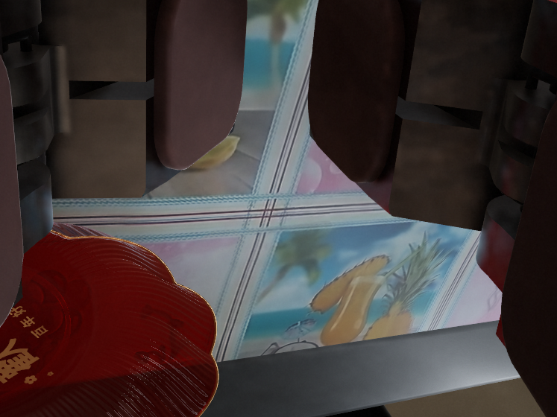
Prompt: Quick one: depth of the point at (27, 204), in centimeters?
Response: Maybe 9.5 centimeters.

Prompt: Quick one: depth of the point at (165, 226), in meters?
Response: Looks like 0.332 meters.

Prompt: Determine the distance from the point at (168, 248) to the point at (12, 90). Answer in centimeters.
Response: approx 25.4 centimeters

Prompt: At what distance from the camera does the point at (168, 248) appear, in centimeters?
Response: 34.0 centimeters.

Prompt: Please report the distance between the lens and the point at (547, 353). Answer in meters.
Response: Its depth is about 0.069 meters.

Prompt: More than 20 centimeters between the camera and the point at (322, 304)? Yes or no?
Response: Yes

